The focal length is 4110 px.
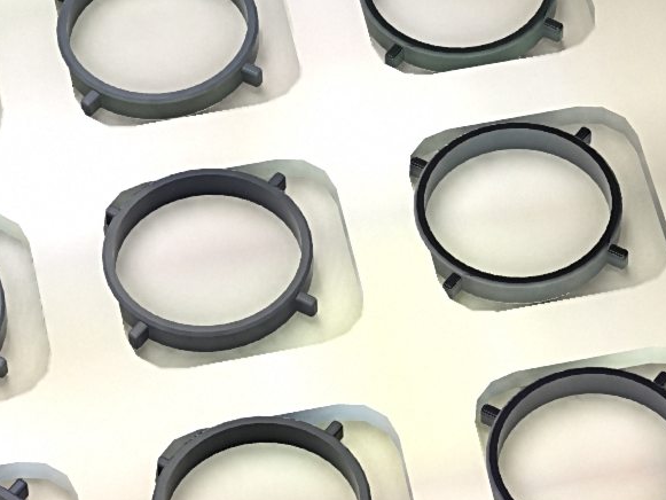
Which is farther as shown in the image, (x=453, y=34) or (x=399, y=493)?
(x=453, y=34)

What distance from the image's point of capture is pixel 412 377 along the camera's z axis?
2.904 feet

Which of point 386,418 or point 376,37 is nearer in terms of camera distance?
point 386,418

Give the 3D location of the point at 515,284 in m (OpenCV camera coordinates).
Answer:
(0.040, 0.008, 0.898)

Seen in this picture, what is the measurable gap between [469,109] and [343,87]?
29 mm

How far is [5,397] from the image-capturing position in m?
0.893

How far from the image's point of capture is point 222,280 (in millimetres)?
910

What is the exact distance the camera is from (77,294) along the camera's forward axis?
35.48 inches

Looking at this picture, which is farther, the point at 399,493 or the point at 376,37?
the point at 376,37

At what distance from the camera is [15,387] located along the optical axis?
0.894 metres

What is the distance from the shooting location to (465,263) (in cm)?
91.1

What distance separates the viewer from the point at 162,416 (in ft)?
2.890

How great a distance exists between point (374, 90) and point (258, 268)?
5.3 centimetres

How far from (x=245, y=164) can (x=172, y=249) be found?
0.084 feet

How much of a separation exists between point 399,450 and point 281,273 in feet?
0.180

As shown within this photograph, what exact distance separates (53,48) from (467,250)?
4.29 inches

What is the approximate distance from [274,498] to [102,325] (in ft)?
0.185

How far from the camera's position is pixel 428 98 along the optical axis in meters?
0.931

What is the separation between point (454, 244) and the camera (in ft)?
2.999

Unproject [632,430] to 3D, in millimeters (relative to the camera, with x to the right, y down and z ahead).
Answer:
(64, 39, 883)

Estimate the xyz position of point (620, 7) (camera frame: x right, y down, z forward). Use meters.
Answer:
(0.066, -0.056, 0.946)
